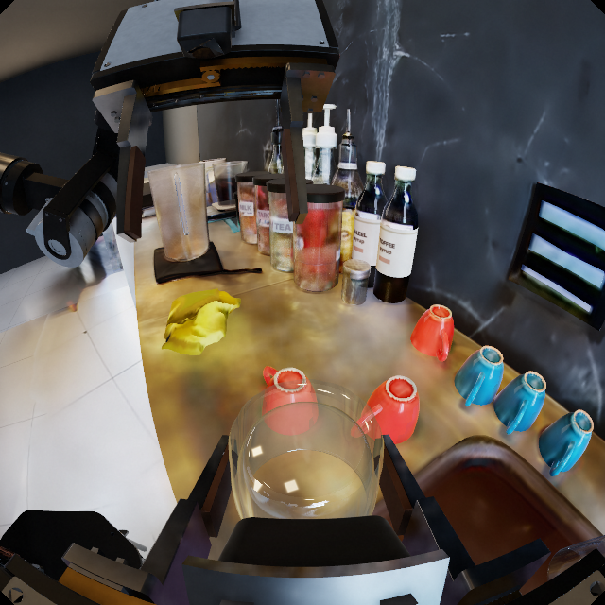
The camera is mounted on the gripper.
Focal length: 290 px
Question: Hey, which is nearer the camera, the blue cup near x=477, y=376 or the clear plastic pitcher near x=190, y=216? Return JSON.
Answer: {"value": "blue cup"}

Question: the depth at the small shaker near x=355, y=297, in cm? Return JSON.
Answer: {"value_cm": 48.1}

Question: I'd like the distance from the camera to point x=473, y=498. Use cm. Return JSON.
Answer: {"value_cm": 19.9}

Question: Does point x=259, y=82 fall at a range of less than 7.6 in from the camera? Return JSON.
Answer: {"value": true}

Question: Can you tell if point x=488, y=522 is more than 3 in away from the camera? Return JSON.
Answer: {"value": true}

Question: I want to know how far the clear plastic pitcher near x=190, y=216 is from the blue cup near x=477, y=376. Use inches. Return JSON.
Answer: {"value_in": 24.1}

